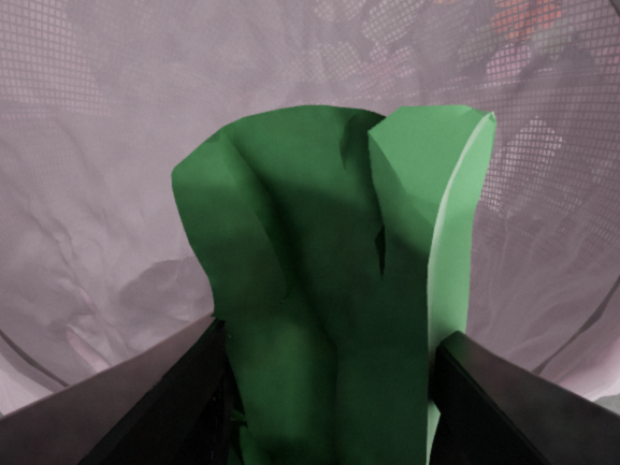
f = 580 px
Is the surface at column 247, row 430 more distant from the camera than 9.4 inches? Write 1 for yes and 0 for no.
0
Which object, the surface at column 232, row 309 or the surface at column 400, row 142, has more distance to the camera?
the surface at column 232, row 309
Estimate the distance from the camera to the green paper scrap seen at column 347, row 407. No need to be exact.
4 inches
